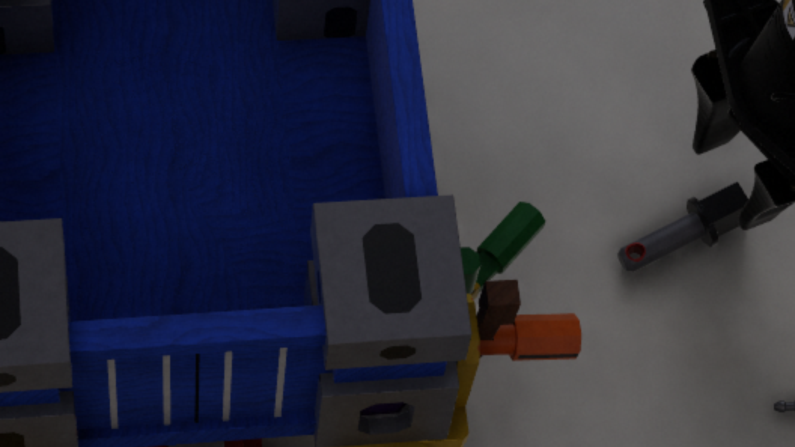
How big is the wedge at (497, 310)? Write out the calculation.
Actual span ≈ 1.8 cm
Endpoints: (478, 310), (517, 310)
Apparent span = 517 - 478 = 39 px
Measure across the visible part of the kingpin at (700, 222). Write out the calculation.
Actual span ≈ 7.0 cm
Endpoints: (633, 272), (743, 192)
Apparent span = sqrt((743 - 633)^2 + (272 - 192)^2) = 136 px
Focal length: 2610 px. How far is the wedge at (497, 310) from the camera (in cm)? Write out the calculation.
Distance from the camera = focal length * actual span / apparent span = 2610 * 1.8 / 39 = 120.5 cm
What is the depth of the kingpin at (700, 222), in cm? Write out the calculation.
Distance from the camera = focal length * actual span / apparent span = 2610 * 7.0 / 136 = 134.3 cm
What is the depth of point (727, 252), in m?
1.365
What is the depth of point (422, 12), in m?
1.408
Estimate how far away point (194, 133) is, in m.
1.222
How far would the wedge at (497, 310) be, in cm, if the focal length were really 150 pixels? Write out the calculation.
Distance from the camera = focal length * actual span / apparent span = 150 * 1.8 / 39 = 6.9 cm
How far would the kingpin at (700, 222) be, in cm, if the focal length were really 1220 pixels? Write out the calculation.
Distance from the camera = focal length * actual span / apparent span = 1220 * 7.0 / 136 = 62.8 cm
